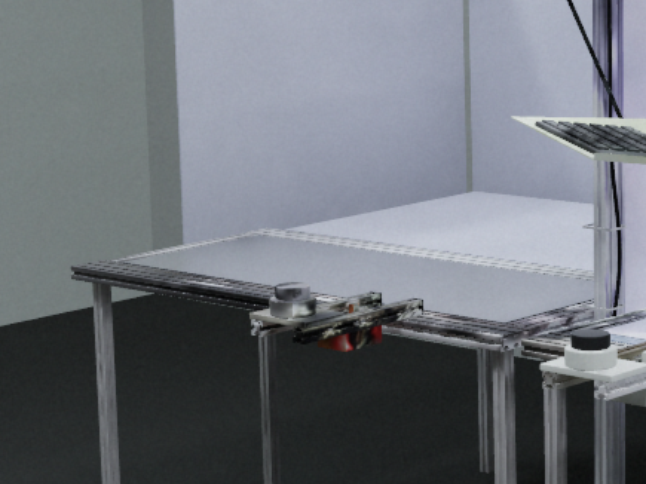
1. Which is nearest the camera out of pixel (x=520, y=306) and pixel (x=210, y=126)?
pixel (x=520, y=306)
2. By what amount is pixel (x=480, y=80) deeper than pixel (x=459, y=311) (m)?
1.47
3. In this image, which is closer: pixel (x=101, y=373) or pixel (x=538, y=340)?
pixel (x=538, y=340)
